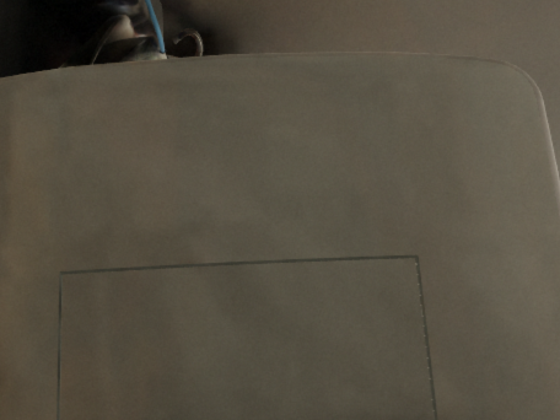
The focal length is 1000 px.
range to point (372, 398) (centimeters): 11.0
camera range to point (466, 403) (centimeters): 11.1
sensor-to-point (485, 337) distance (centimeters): 11.4
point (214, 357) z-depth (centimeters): 11.1
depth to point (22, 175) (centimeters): 12.1
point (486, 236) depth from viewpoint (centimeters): 11.9
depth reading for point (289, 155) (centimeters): 12.2
